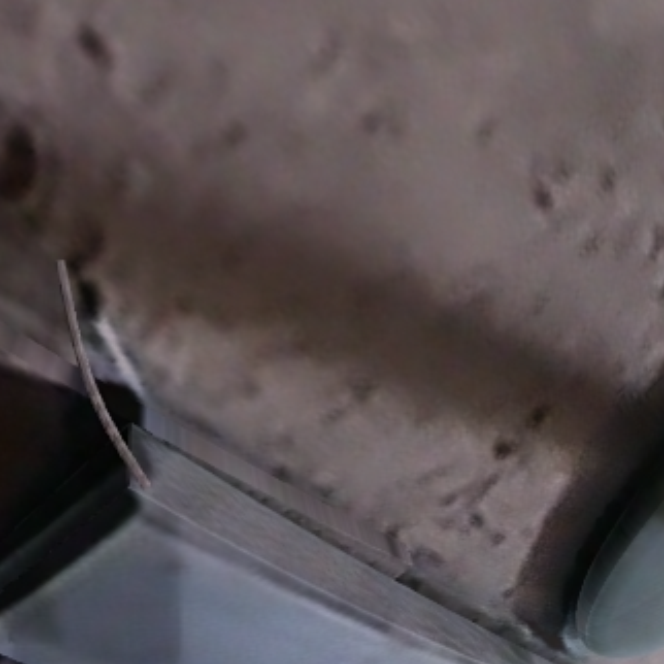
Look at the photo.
Distance (the pale blue metal channel at (106, 574), pixel (40, 351)): 6.4 cm
Distance (pixel (363, 141), pixel (378, 180)): 1.1 cm
Distance (pixel (504, 559), pixel (27, 308)): 22.9 cm
Distance (pixel (605, 46), pixel (213, 15)): 11.1 cm
the pale blue metal channel at (106, 574) depth estimate: 14.9 cm
pixel (363, 141) z-depth: 15.0 cm
pixel (40, 351) z distance from camera: 15.3 cm
